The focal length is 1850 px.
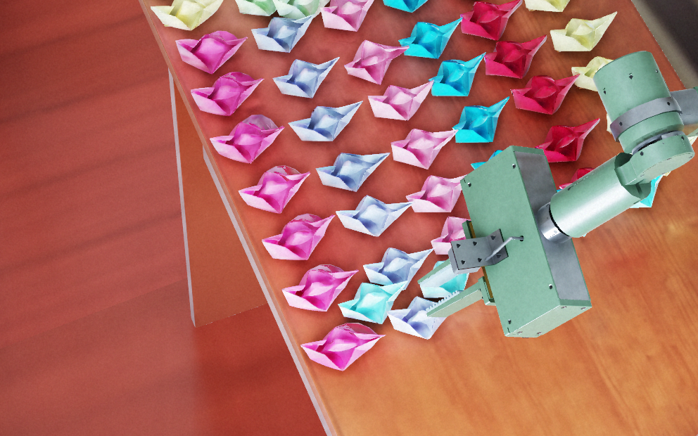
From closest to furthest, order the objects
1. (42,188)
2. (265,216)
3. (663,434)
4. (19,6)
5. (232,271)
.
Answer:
(663,434), (265,216), (232,271), (42,188), (19,6)

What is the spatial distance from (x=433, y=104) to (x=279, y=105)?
0.521 ft

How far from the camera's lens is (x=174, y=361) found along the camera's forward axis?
101.42 inches

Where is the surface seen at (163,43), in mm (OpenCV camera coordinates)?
(-194, -183, 1939)

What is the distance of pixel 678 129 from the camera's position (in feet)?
5.030

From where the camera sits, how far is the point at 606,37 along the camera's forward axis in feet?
6.427

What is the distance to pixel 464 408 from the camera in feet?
5.651

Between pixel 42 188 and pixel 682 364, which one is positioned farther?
pixel 42 188

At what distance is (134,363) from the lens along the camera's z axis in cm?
257.3

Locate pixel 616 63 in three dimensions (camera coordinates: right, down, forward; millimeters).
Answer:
(220, -127, 1526)

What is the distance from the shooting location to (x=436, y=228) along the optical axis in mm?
1827

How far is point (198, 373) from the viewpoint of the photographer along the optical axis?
2568 mm

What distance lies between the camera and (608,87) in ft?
5.021

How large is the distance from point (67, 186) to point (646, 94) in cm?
137.8

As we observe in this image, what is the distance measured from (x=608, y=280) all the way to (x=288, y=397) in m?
0.844

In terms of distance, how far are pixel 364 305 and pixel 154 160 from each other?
1051mm

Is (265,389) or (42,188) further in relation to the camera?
(42,188)
